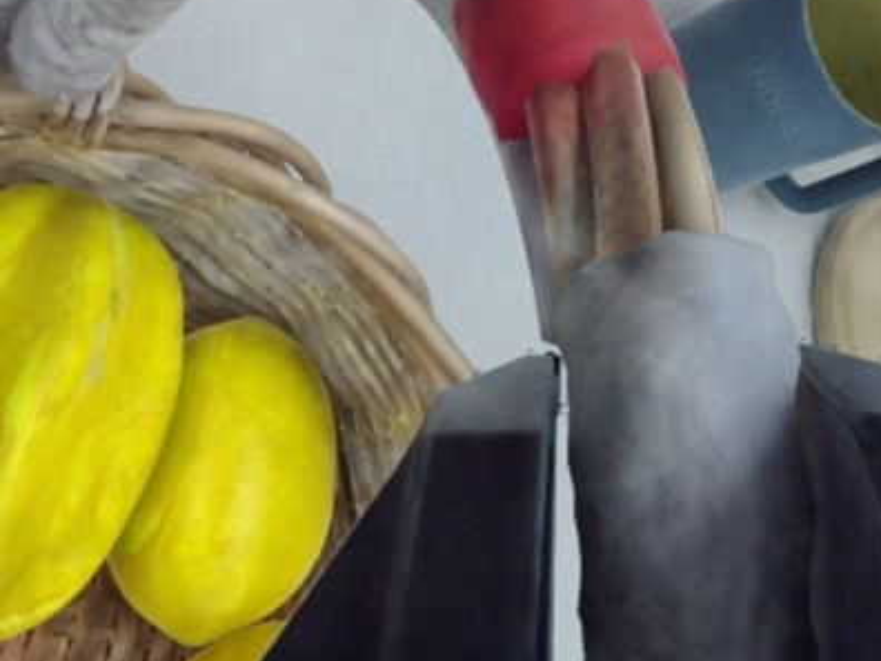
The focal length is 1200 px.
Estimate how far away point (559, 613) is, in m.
0.42
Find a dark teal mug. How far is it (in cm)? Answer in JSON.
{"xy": [764, 101], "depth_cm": 45.1}
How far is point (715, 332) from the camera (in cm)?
7.5
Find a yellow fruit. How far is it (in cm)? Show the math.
Location: (216, 559)
Edge pixels: (182, 643), (289, 338)
Span in pixels = √((289 - 182)² + (643 - 338)²) = 323 px
Real span ≈ 7.1 cm
Distance = focal length × real span / span in pixels = 1200 × 7.1 / 323 = 26.4 cm
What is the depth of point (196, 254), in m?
0.30
